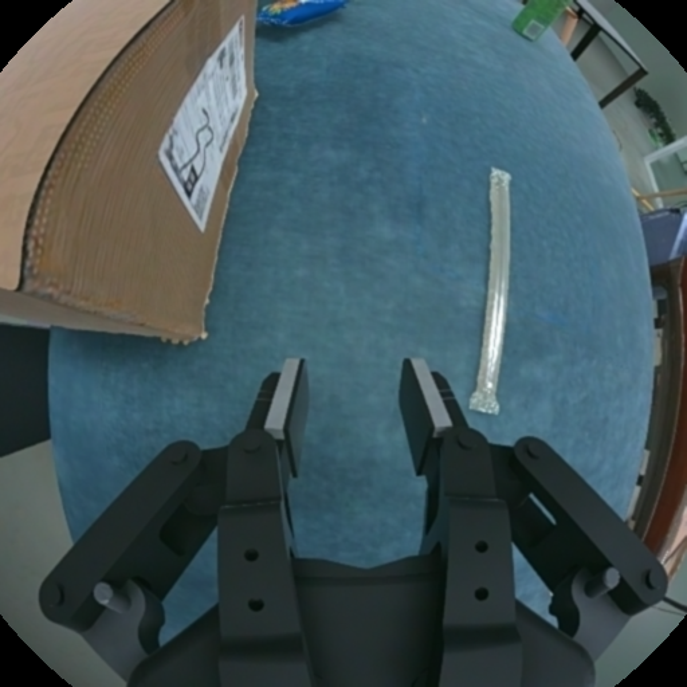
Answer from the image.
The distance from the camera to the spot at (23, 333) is 0.197 m.
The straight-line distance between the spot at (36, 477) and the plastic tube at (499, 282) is 1.684 m.
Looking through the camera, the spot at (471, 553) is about 0.039 m away.
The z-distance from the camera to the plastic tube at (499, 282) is 0.210 m.
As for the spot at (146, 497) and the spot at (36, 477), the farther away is the spot at (36, 477).
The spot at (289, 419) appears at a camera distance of 0.078 m.
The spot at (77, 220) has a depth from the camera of 0.050 m.
